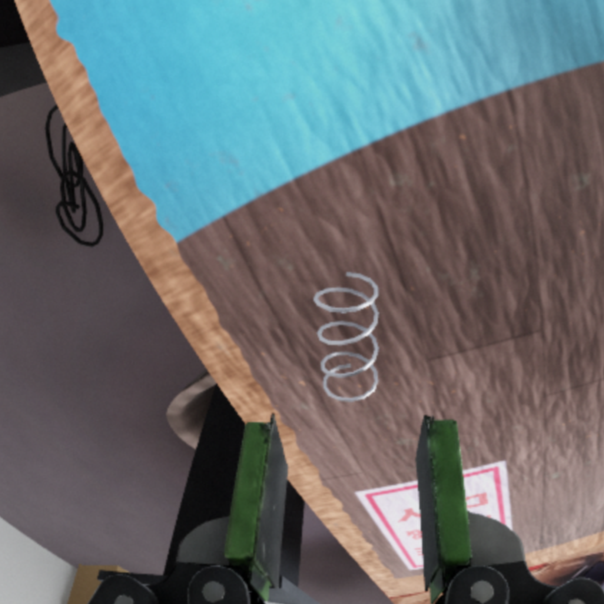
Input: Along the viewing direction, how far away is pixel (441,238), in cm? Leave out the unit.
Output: 13.0
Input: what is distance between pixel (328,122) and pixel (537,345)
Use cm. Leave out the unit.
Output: 11.2
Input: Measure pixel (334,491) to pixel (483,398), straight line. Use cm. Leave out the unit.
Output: 9.8
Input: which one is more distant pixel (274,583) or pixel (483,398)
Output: pixel (483,398)
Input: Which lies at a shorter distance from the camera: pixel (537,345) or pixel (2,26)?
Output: pixel (537,345)
